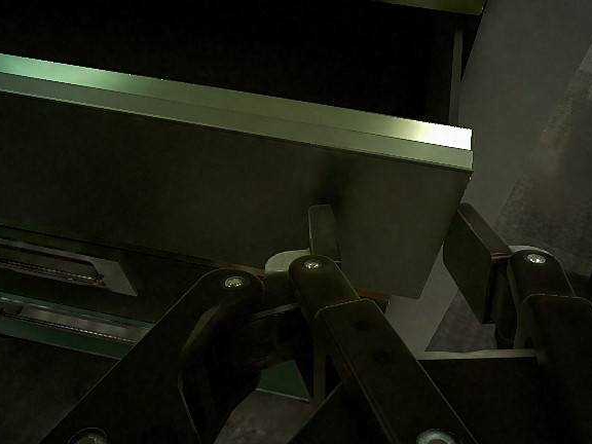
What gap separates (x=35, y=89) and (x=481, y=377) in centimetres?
14.5

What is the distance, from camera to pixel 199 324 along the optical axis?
0.313 ft

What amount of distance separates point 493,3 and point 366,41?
0.386 ft

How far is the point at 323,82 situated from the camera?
26.5 centimetres

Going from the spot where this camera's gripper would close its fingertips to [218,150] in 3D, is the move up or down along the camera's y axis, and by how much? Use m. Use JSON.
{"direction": "up", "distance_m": 0.024}

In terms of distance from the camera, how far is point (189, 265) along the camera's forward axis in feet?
1.215

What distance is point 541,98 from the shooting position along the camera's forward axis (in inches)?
7.98

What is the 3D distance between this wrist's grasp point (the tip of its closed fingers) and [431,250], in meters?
0.017

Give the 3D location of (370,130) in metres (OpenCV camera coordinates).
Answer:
(0.022, -0.027, 0.142)

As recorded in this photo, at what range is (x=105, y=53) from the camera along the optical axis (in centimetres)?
27.9

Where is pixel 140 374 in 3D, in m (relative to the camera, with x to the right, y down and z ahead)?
(-0.025, 0.025, 0.082)

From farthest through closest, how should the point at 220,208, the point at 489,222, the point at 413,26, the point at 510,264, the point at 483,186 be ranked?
the point at 413,26 → the point at 489,222 → the point at 483,186 → the point at 220,208 → the point at 510,264

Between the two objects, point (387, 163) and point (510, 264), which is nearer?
point (510, 264)

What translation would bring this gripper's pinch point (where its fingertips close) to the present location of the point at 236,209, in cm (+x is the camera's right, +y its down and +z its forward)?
(-5.1, -0.7, 1.0)

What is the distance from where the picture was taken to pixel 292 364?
49.1 centimetres

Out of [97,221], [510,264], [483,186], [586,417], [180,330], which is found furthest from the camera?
[483,186]

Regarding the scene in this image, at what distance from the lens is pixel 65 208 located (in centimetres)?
19.9

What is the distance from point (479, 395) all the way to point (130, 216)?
15.0 centimetres

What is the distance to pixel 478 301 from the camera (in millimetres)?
134

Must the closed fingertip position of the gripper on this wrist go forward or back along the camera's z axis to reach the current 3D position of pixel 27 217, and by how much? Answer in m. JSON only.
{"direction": "forward", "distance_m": 0.049}

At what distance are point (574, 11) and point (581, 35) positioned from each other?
0.010 meters

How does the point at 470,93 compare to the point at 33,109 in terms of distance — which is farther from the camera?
the point at 470,93

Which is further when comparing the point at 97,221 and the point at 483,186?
the point at 483,186

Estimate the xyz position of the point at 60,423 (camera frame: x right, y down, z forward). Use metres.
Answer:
(-0.034, 0.029, 0.073)

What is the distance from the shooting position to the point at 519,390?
8.1 cm

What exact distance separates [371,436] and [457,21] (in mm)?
164
